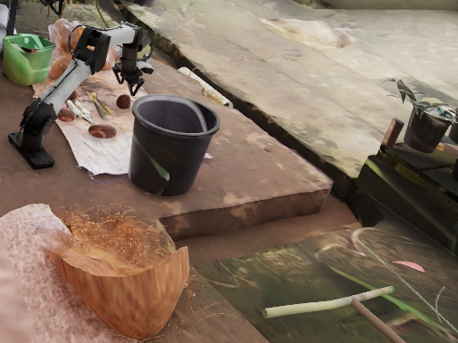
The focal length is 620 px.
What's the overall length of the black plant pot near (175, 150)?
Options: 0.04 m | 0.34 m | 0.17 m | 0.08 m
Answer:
0.34 m
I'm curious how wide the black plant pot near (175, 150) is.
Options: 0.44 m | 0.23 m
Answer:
0.23 m
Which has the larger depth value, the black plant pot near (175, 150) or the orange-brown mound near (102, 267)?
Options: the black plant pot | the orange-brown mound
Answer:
the black plant pot
